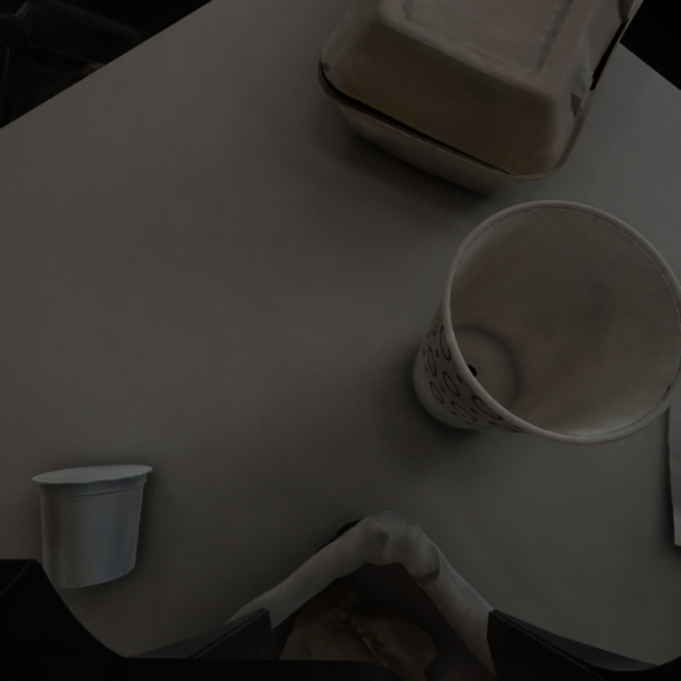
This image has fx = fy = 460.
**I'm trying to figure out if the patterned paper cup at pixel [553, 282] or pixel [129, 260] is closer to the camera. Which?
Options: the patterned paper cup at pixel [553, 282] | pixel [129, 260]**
the patterned paper cup at pixel [553, 282]

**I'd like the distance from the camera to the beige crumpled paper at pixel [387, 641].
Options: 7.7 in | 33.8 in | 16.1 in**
7.7 in

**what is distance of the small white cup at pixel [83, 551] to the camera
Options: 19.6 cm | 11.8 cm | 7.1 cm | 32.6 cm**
19.6 cm

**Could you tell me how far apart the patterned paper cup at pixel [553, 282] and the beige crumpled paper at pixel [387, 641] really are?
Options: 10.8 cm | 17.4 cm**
17.4 cm

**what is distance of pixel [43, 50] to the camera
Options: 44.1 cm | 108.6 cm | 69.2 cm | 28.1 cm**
108.6 cm

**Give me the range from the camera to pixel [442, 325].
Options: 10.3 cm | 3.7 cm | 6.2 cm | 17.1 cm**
17.1 cm

